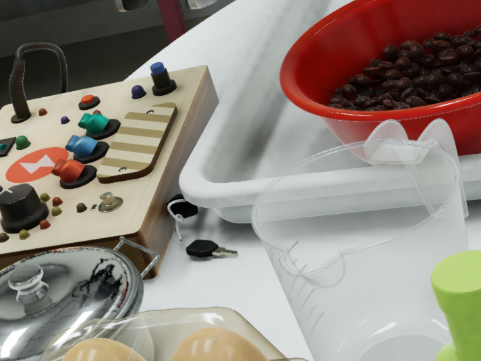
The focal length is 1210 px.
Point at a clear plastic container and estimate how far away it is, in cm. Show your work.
Pixel: (377, 254)
Edges: (293, 313), (466, 233)
Apparent span = sqrt((466 - 293)^2 + (313 - 233)^2) = 191 px
Physical span ≈ 7.3 cm
Depth = focal length * physical span / apparent span = 1210 * 7.3 / 191 = 46.2 cm
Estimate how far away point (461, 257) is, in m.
0.352
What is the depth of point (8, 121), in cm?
79.9
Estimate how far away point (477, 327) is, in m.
0.341
